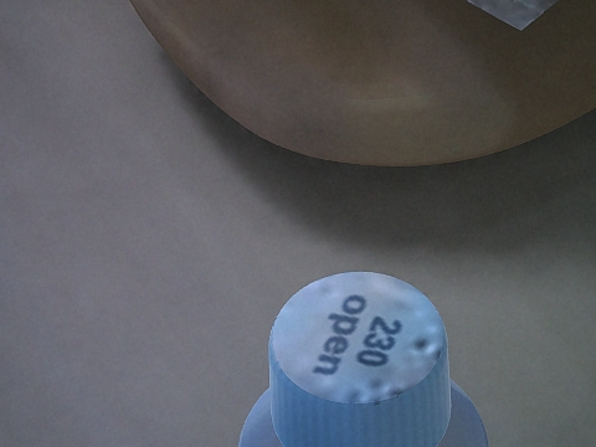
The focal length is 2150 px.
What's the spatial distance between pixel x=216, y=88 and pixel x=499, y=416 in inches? 4.9 inches
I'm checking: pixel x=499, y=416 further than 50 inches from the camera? no
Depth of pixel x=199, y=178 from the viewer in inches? 25.9 inches
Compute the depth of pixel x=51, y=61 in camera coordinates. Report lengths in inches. 27.5 inches
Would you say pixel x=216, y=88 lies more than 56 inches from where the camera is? no
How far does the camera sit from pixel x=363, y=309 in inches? 15.5 inches
